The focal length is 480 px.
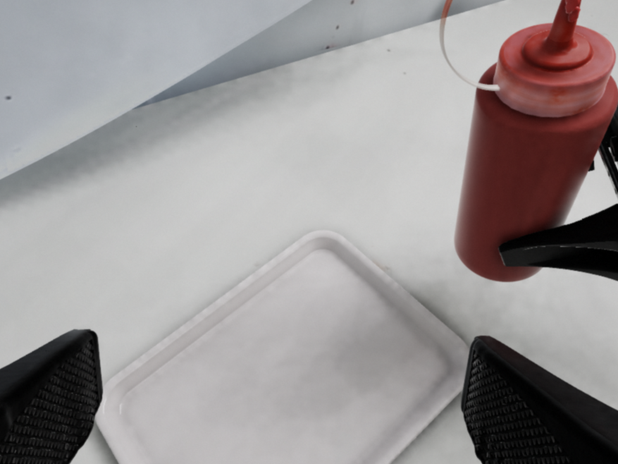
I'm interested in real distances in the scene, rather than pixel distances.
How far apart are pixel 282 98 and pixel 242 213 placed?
0.185 meters

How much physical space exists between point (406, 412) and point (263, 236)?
21.0 centimetres

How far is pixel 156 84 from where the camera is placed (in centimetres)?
47.1

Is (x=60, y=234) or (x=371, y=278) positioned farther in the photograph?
(x=60, y=234)

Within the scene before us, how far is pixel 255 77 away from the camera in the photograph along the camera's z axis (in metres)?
0.626

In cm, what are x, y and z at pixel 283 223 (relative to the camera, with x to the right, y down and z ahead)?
(-2.6, -0.9, 48.3)

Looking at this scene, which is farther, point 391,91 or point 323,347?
point 391,91

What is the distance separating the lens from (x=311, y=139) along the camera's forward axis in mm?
551

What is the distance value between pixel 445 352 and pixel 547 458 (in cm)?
31.8

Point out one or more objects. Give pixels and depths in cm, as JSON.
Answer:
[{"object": "red sauce bottle", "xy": [534, 177], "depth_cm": 26.2}]

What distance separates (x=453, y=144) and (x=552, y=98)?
0.309 meters

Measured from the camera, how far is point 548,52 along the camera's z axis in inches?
9.17

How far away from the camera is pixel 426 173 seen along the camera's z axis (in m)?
0.512

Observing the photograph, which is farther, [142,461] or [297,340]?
[297,340]

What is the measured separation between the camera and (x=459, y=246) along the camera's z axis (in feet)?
1.185

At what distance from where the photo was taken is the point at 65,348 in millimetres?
101

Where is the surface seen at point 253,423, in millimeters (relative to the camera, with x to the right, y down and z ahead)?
(-43, 148, 367)

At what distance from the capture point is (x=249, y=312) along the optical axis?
0.423 metres
